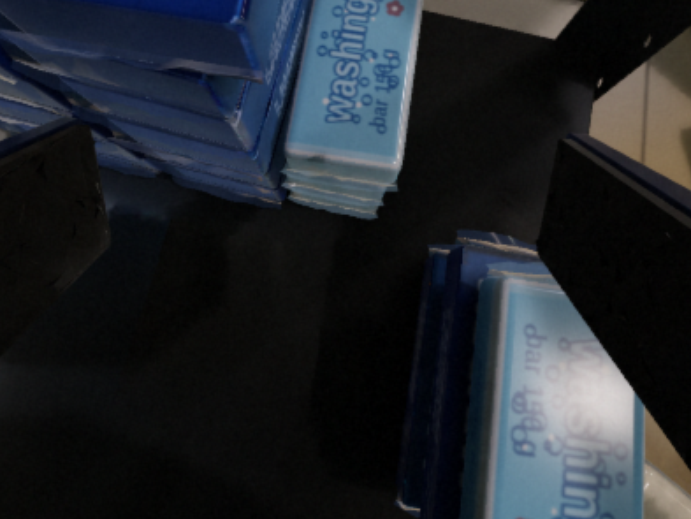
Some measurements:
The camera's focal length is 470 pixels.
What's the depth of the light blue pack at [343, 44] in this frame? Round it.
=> The camera is 0.19m from the light blue pack at [343, 44].
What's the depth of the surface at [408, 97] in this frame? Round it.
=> The camera is 0.19m from the surface at [408, 97].
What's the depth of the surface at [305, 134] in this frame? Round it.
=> The camera is 0.19m from the surface at [305, 134].
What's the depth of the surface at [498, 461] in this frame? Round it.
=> The camera is 0.15m from the surface at [498, 461].
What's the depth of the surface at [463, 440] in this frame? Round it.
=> The camera is 0.18m from the surface at [463, 440].
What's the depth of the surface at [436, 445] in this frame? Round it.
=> The camera is 0.19m from the surface at [436, 445].
